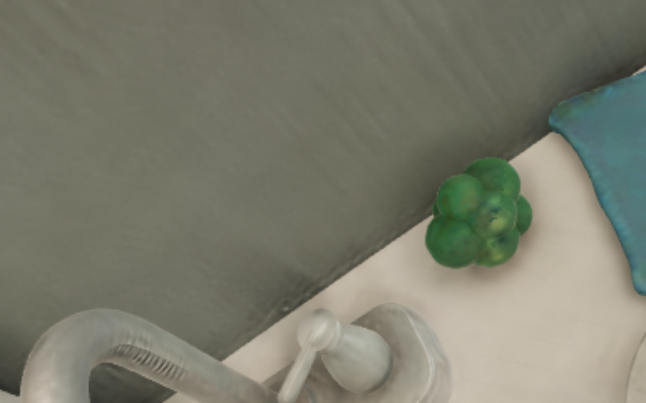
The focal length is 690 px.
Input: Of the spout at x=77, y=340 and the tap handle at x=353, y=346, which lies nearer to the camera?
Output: The spout.
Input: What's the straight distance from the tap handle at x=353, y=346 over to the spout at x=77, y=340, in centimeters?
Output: 12.1 cm.
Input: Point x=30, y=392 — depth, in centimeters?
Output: 18.8 cm.
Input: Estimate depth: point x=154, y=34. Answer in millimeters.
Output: 249 mm.
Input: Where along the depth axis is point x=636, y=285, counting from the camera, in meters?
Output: 0.273 m.
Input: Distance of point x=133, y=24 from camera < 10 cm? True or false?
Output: False.
